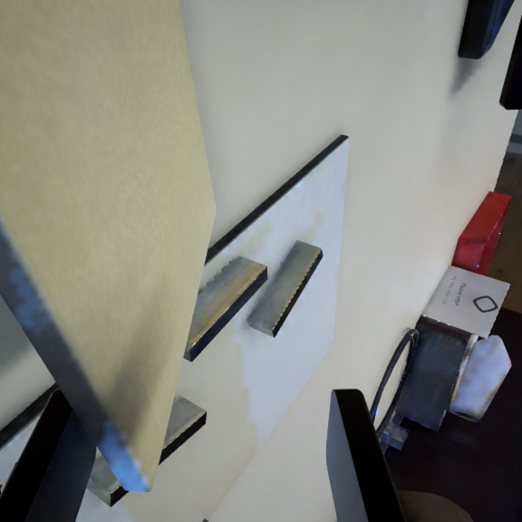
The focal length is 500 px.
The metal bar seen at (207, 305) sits 10.1 centimeters from the gripper's fingertips.
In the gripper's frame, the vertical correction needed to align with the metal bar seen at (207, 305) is 2.7 centimeters down.
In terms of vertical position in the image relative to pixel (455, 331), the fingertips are further down.
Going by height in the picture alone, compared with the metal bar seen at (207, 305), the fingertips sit lower.
